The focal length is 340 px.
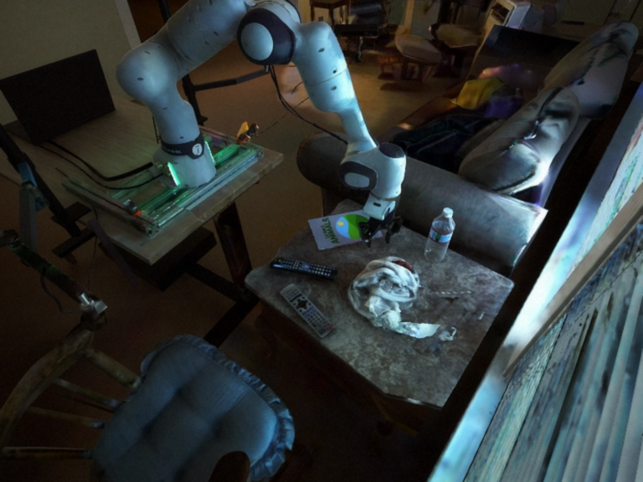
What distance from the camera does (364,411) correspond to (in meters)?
1.32

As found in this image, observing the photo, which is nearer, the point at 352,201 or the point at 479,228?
the point at 479,228

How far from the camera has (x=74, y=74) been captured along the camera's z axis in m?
1.32

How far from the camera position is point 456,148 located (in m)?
1.38

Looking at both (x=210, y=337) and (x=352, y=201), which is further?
(x=210, y=337)

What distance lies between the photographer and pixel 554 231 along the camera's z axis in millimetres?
2004

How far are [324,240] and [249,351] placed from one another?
67.8 centimetres

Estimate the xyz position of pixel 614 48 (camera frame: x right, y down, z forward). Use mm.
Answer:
(1318, -869, 1546)

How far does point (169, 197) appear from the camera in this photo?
1.05 meters

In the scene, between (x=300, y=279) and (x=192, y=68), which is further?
(x=300, y=279)

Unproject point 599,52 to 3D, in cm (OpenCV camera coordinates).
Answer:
(124.2, -84.5, 153.6)

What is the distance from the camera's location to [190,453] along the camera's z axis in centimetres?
81.8

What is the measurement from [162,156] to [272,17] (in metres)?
0.56

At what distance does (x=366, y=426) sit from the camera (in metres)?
1.29

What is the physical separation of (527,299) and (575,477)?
91.1 centimetres

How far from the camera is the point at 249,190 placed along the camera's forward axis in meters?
2.33

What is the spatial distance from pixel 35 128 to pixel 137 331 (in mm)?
922

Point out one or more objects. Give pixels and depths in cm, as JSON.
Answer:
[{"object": "grey remote control", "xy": [321, 330], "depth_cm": 91.1}, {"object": "rocking chair", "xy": [63, 354], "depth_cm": 77.0}, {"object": "white towel", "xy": [383, 310], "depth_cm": 91.2}]
